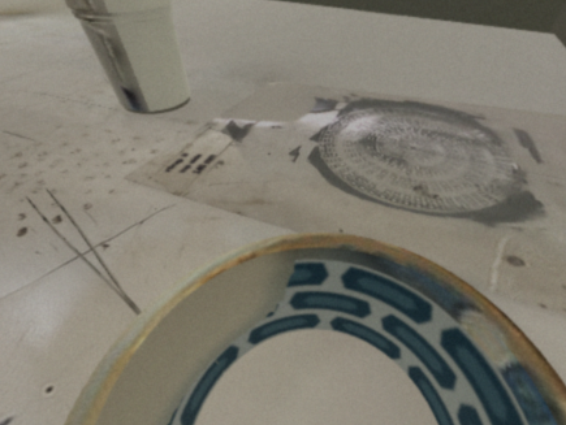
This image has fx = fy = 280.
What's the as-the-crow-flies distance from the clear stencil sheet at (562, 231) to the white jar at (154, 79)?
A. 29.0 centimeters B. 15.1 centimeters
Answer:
A
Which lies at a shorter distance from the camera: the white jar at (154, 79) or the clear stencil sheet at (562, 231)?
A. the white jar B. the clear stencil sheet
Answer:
B
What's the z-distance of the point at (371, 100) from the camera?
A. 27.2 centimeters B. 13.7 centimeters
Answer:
A
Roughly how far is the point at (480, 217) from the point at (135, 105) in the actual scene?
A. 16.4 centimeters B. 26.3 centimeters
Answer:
B
